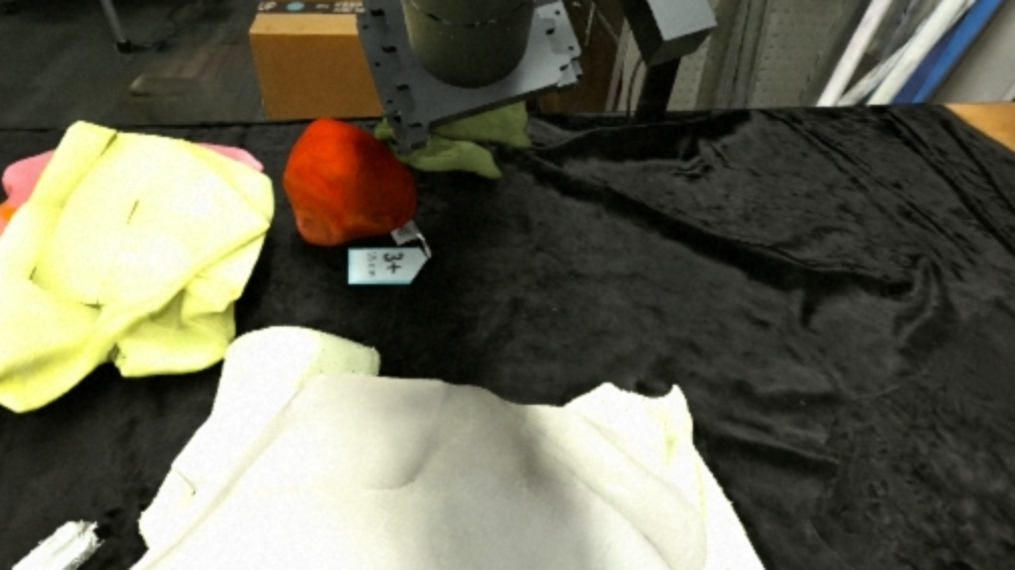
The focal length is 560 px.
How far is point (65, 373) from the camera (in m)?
0.260
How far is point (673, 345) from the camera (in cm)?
34.7
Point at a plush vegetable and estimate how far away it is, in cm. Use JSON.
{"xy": [329, 170], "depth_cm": 31.7}
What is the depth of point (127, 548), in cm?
24.1
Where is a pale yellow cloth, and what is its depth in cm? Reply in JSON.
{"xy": [146, 278], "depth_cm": 28.4}
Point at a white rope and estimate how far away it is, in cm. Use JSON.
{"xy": [61, 550], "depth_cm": 22.8}
